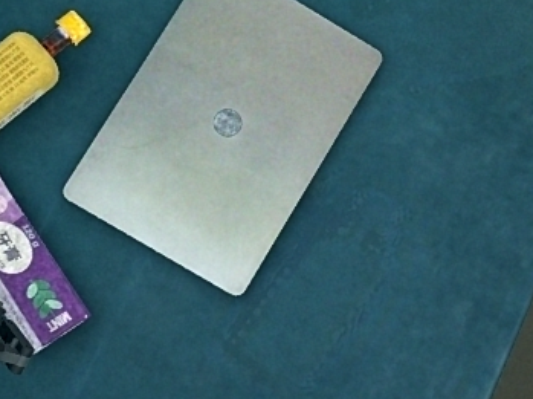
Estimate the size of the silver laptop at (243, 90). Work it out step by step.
Physical span ≈ 30.3 cm
Opposite edges: (149, 247), (297, 2)
Span in pixels = √((297 − 149)² + (247 − 2)²) = 286 px
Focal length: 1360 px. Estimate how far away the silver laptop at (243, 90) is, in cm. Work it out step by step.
Depth = focal length × physical span / span in pixels = 1360 × 30.3 / 286 = 144.1 cm
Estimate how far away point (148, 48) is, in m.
1.435
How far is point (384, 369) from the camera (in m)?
1.438
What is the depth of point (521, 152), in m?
1.494
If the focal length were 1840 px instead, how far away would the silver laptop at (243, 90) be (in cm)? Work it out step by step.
Depth = focal length × physical span / span in pixels = 1840 × 30.3 / 286 = 194.9 cm
